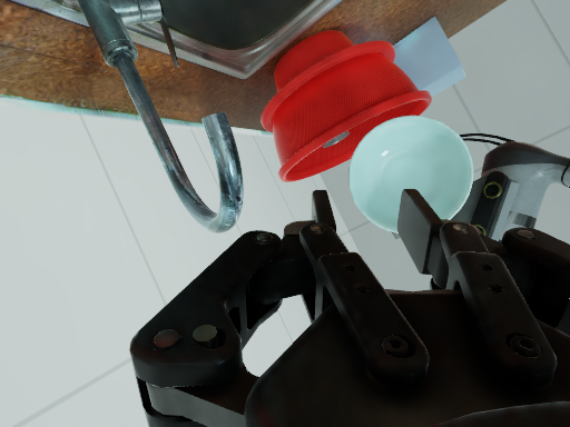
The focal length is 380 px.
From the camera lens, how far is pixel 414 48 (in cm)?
108.1

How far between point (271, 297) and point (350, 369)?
5.2cm

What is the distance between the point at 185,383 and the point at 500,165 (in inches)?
25.21

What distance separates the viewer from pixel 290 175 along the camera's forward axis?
97.3cm

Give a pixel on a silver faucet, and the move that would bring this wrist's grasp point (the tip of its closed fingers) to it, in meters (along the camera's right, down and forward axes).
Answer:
(104,11), offset (-0.248, -0.235, 0.270)

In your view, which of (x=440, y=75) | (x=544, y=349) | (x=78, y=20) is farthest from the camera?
(x=440, y=75)

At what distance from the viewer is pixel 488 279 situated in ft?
0.304

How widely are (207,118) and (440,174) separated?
0.270 metres

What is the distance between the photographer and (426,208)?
146mm

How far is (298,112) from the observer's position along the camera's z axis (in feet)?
2.549

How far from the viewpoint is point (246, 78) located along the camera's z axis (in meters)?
0.882

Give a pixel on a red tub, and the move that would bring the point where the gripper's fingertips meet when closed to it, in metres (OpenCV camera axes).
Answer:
(291, 72), offset (-0.022, -0.310, 0.665)

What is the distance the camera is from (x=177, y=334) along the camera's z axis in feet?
0.269

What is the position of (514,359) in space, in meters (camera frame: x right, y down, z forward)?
(0.043, 0.027, 0.071)

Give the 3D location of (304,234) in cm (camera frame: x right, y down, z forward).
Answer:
(0.6, 0.7, 12.3)

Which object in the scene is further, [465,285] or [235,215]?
[235,215]

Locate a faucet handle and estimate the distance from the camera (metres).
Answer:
[147,10], 0.469 metres

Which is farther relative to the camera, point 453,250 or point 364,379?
point 453,250

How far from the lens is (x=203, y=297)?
9.4 centimetres

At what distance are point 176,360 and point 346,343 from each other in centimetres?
3.6
